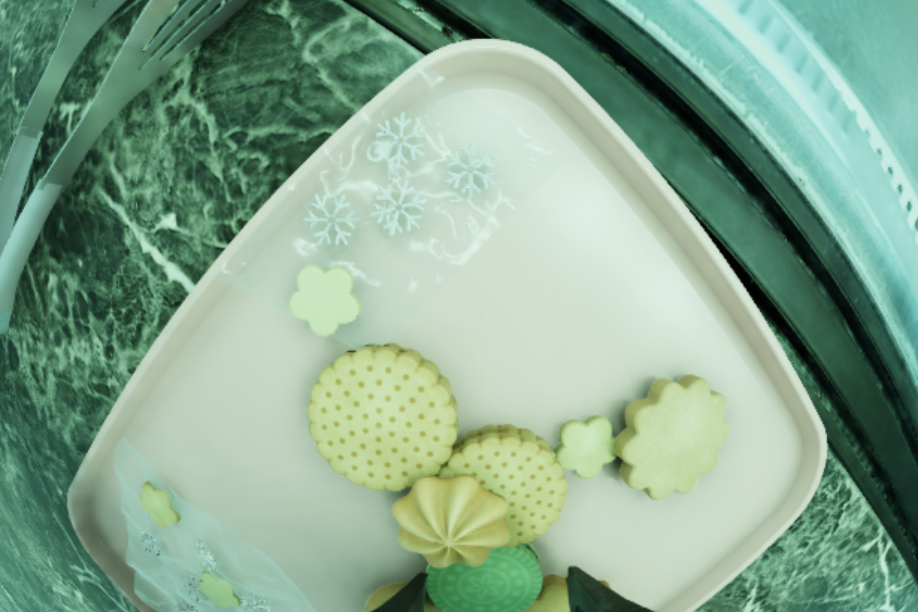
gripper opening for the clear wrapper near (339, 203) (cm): 5.2
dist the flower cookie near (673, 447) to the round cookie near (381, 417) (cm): 9.1
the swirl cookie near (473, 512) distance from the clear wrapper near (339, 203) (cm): 9.5
